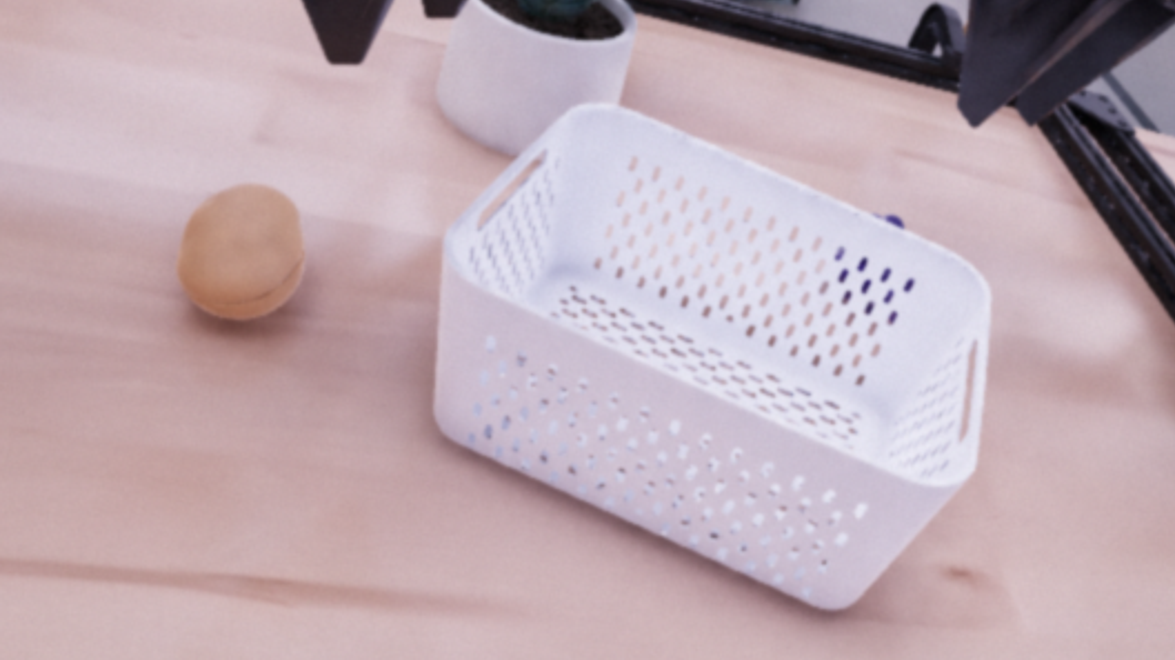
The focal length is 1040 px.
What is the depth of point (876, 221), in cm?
44.5
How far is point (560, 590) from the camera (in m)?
0.353
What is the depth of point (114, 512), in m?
0.323
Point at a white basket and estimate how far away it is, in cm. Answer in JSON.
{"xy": [489, 281], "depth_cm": 40.4}
